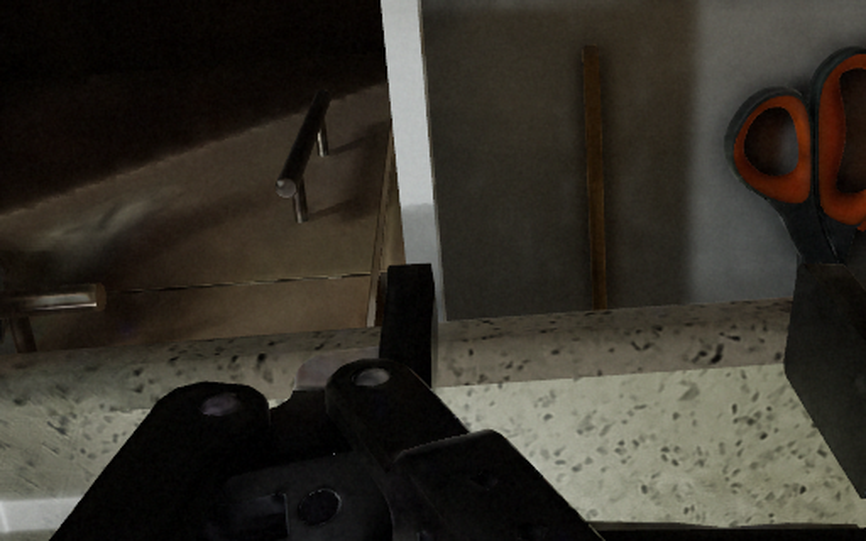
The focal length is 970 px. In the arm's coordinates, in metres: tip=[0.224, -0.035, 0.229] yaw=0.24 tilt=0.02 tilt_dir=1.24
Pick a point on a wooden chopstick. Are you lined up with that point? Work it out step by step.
Wooden chopstick: at (597, 283)
Spot straight below the gripper: (502, 49)
Gap right in the picture ≈ 0.044 m
Gap up in the picture ≈ -0.105 m
Picture right, in the arm's axes = (cos(yaw), sin(yaw)) = (cos(0.24), sin(0.24)) = (0.971, 0.238)
Picture up, in the arm's axes = (-sin(yaw), cos(yaw)) = (-0.238, 0.971)
Move = gap right × picture right + gap up × picture up = 0.044 × (0.971, 0.238) + (-0.105) × (-0.238, 0.971) = (0.068, -0.091) m
Goal = tip + move = (0.224, -0.035) + (0.068, -0.091) = (0.292, -0.126) m
Length of the move = √(0.068² + (-0.091)²) = 0.114 m
Lined up (within 0.02 m)? 0.114 ≥ 0.02, so no
